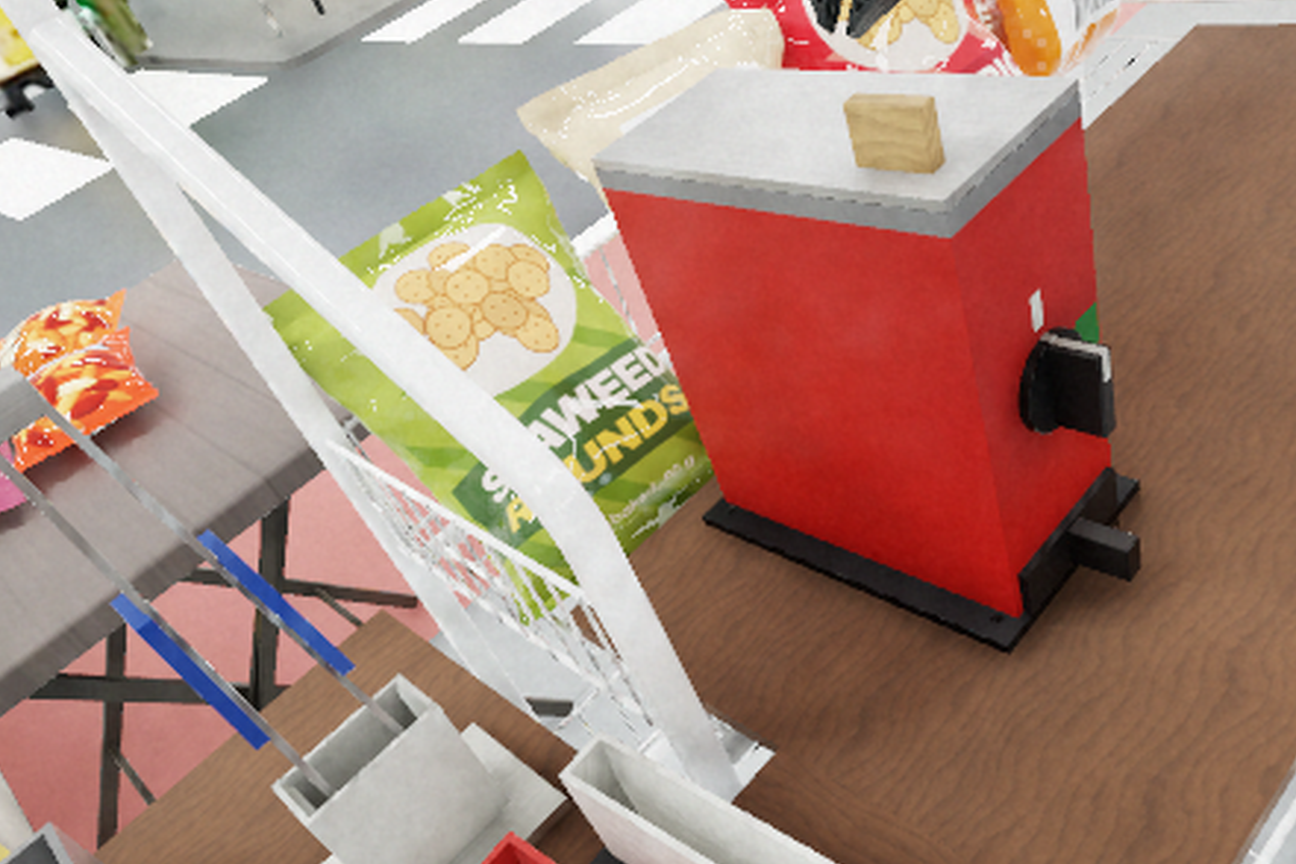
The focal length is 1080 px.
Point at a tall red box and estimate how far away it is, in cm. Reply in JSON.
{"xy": [886, 245], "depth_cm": 33.8}
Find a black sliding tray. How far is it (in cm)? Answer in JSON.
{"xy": [1068, 542], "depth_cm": 42.7}
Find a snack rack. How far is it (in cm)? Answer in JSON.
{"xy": [121, 119], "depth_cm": 40.4}
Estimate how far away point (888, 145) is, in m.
0.326
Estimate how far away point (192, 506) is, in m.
1.095
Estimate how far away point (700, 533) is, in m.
0.532
